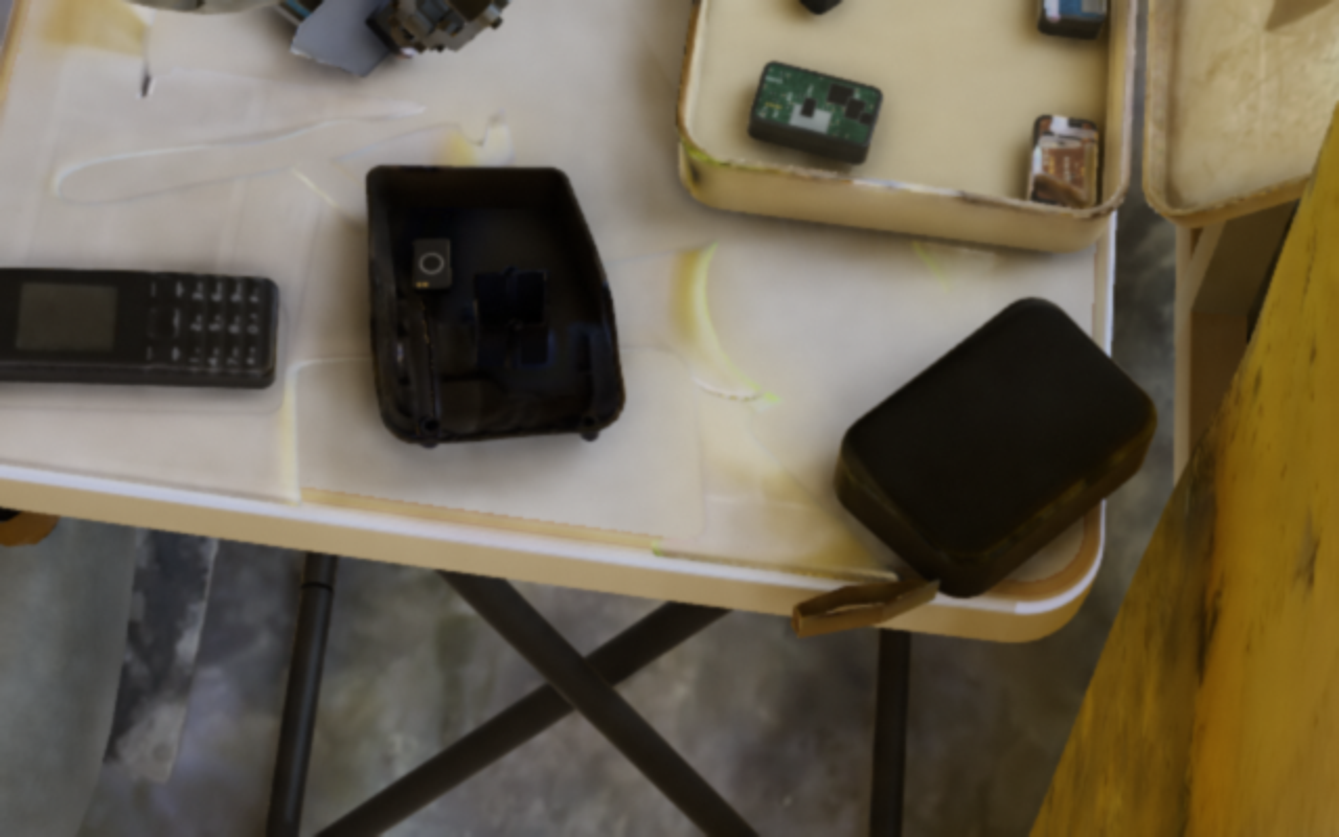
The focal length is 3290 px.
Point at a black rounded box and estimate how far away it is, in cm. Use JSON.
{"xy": [992, 503], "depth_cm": 130.8}
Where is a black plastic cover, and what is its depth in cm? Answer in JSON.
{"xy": [553, 342], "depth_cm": 136.4}
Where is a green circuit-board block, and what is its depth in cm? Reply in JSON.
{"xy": [779, 118], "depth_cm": 141.5}
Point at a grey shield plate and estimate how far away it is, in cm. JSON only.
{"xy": [335, 44], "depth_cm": 142.4}
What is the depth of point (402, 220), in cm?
139.0
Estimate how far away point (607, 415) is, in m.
1.330
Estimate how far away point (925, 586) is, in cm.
130.6
